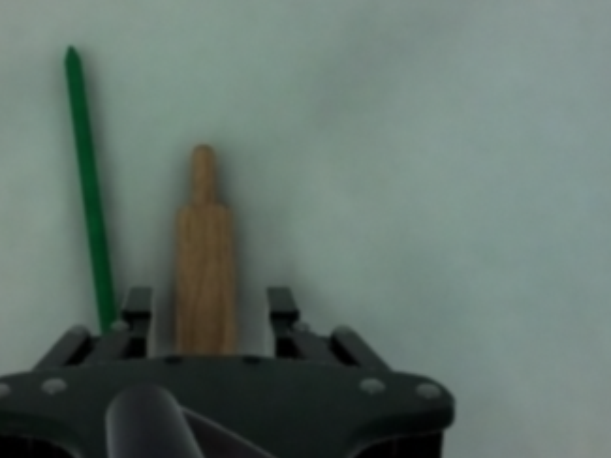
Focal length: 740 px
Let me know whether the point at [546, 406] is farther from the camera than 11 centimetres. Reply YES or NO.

YES

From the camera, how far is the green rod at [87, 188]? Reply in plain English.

The camera is 23.2 centimetres from the green rod at [87, 188].

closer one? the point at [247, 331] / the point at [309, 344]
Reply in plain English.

The point at [309, 344] is closest.

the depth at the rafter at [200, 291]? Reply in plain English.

22.0 centimetres.

